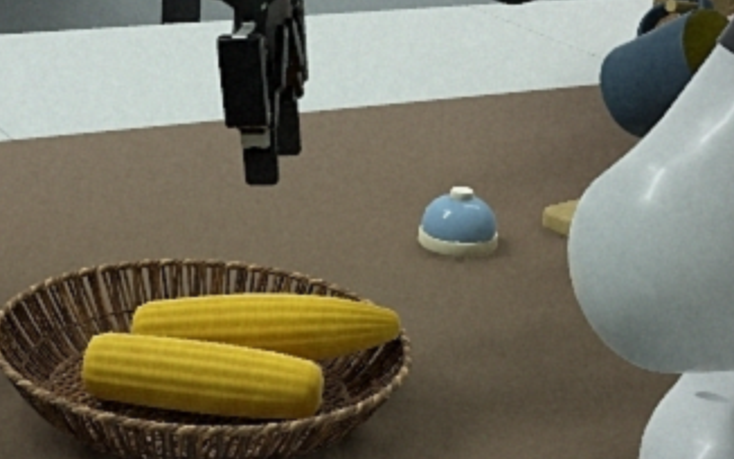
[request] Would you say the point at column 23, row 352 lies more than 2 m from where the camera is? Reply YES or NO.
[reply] NO.
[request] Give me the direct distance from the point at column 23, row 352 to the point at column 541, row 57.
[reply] 1.1 m.
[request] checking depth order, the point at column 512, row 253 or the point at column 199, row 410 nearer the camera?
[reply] The point at column 199, row 410.
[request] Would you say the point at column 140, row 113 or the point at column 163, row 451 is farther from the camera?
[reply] The point at column 140, row 113.
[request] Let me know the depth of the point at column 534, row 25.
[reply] 2.3 m.
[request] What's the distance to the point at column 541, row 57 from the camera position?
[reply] 2.2 m.
